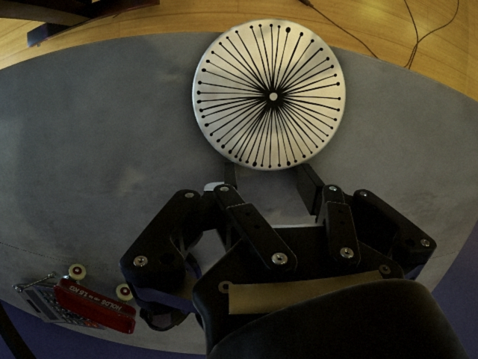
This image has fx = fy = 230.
### Are you pointing at pixel <144, 45> closely enough that the miss is under 5 centimetres?
No

### Say how far the tool tip is from pixel <78, 65>.
It measures 16.5 centimetres.

### What lateral offset do the fingertips have to make up to be aligned with pixel <20, 151>?
My estimate is 22.9 centimetres left.

### How far is pixel <144, 45> in front of your fingers, counting only the gripper's forward direction?
It's 0.5 centimetres.

### In the wrist-mounted camera's frame, is an up or a down shift needed to point at pixel <20, 151>?
Up, as the camera sees it.

### How far does pixel <20, 151> lie from the point of view of this shot?
Pixel <20, 151> sits about 15.2 centimetres away.

